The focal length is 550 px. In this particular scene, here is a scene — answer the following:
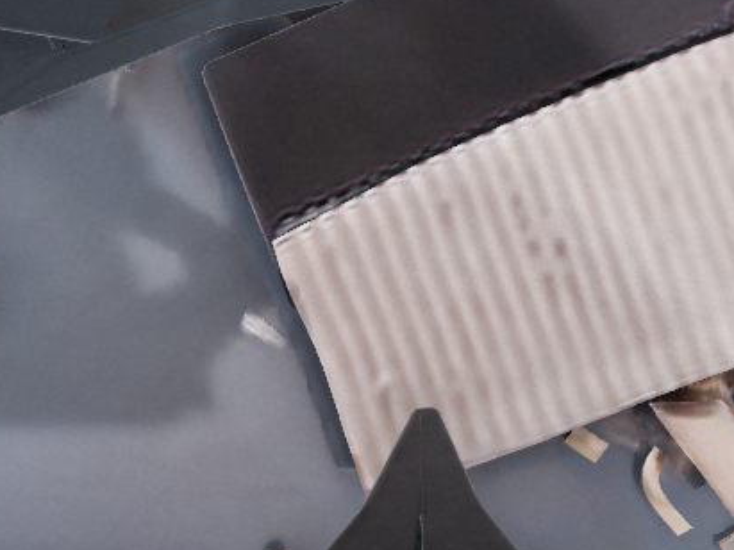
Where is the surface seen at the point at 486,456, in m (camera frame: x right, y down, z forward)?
(0.031, 0.045, 0.137)

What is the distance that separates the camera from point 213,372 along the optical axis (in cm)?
16.3

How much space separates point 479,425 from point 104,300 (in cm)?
11.0

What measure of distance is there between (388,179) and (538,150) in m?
0.041

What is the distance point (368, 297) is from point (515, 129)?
0.193 feet

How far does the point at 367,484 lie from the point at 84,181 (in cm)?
11.9

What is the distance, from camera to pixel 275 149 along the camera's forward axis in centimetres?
15.6

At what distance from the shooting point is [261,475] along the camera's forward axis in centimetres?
15.6

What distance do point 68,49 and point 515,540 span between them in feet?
0.468

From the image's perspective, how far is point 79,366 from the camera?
168mm

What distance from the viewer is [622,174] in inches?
5.32

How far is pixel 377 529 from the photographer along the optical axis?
0.067 meters

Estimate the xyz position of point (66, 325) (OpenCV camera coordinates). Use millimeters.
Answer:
(-80, 13, 171)

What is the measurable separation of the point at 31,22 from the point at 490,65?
13.6cm

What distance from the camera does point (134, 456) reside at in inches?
6.39

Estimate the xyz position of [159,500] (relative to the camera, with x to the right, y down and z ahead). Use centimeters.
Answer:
(-5.1, 5.8, 15.9)

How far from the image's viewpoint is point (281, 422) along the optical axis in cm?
15.8

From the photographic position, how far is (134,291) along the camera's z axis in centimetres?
17.0
